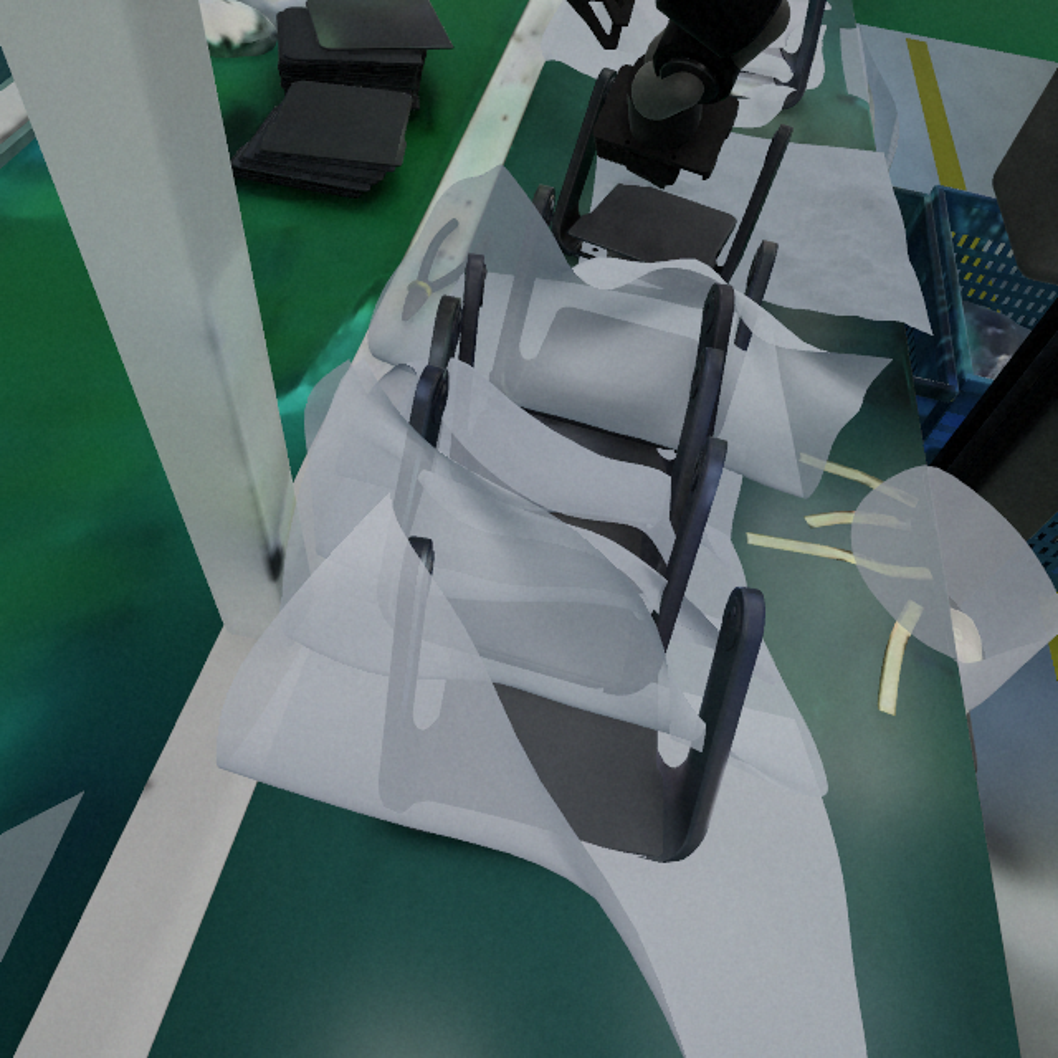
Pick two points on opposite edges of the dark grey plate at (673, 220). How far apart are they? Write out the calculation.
Real span ≈ 12.8 cm
Opposite edges: (595, 207), (720, 249)
Apparent span = √((720 − 595)² + (249 − 207)²) = 132 px
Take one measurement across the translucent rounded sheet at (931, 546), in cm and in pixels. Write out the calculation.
Real span ≈ 15.8 cm
Opposite edges: (880, 484), (1026, 661)
Apparent span = √((1026 − 880)² + (661 − 484)²) = 229 px
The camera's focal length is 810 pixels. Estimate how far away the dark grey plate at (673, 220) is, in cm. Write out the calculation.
Depth = focal length × real span ÷ apparent span = 810 × 12.8 ÷ 132 = 78.5 cm
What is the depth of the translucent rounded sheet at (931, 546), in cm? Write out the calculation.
Depth = focal length × real span ÷ apparent span = 810 × 15.8 ÷ 229 = 55.9 cm
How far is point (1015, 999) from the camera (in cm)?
110.2
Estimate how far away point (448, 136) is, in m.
0.89
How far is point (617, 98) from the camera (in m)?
0.66
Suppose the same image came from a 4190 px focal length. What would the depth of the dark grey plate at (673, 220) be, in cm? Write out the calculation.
Depth = focal length × real span ÷ apparent span = 4190 × 12.8 ÷ 132 = 406.3 cm
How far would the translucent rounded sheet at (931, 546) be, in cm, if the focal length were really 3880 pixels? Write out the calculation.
Depth = focal length × real span ÷ apparent span = 3880 × 15.8 ÷ 229 = 267.7 cm
